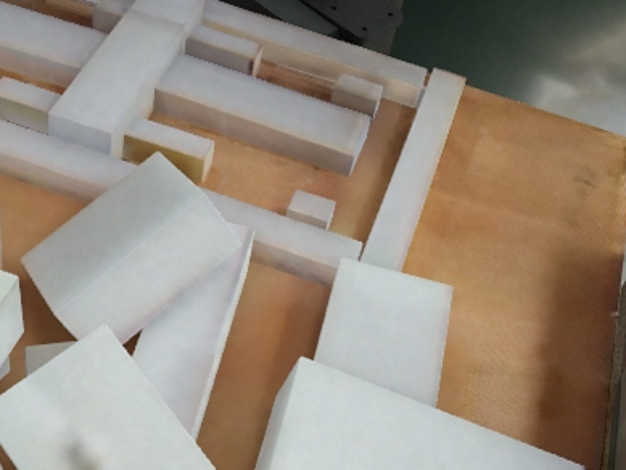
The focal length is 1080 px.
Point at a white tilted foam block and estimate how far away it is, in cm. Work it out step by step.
Pixel: (145, 234)
Endpoints: (53, 315), (205, 195)
Apparent size = √((205 - 53)² + (315 - 195)²) = 194 px
Actual size ≈ 11.4 cm
Distance from the camera = focal length · actual size / apparent size = 1080 · 11.4 / 194 = 63.5 cm
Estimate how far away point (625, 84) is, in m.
2.180
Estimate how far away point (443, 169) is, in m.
0.911
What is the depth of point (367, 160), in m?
0.900
